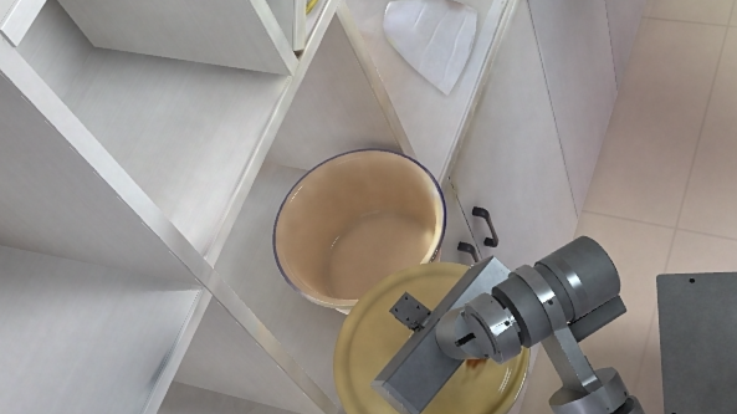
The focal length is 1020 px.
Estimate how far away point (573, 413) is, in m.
0.811
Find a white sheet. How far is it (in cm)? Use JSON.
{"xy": [446, 39], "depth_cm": 159.5}
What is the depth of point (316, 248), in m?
1.423
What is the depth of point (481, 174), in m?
1.626
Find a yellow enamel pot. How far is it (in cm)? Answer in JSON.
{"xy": [389, 200], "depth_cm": 143.5}
